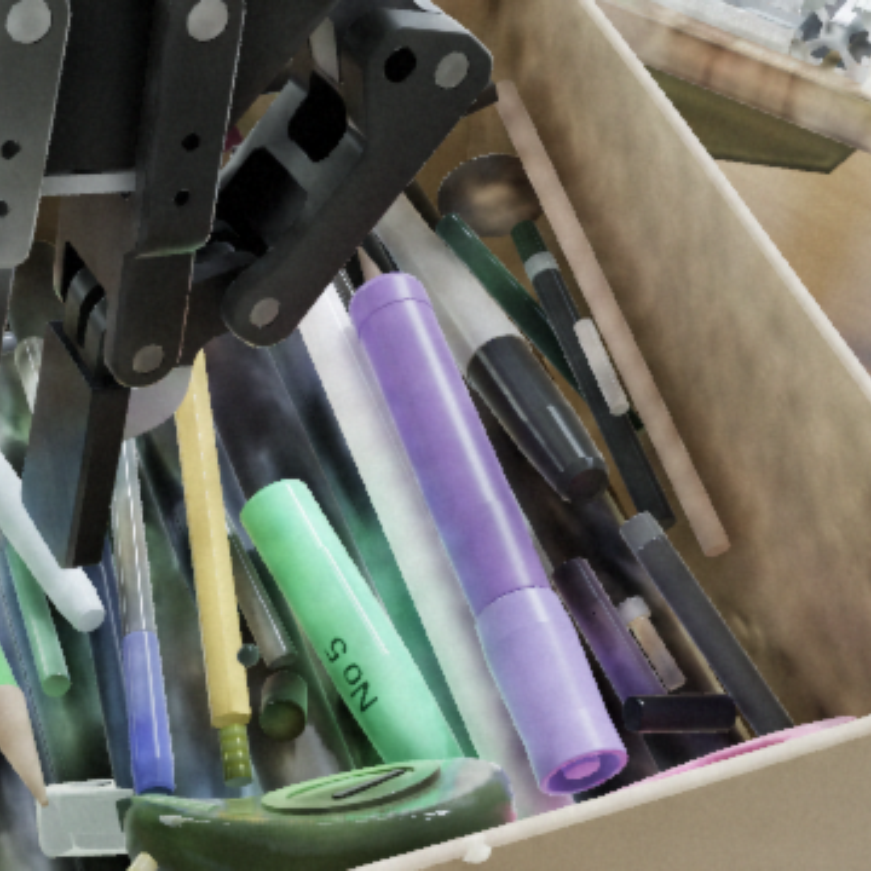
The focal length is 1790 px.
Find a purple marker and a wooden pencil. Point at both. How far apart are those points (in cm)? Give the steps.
Purple marker: pixel (502, 535), depth ~ 34.7 cm
Wooden pencil: pixel (623, 342), depth ~ 39.2 cm
Offset in the image plane ~ 5.1 cm
Depth offset = 39.2 - 34.7 = 4.5 cm
Total distance = sqrt(offset in the image plane**2 + depth offset**2) = sqrt(5.1**2 + 4.5**2) = 6.8 cm
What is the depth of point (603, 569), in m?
0.38
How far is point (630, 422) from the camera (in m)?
0.39
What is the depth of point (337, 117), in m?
0.29
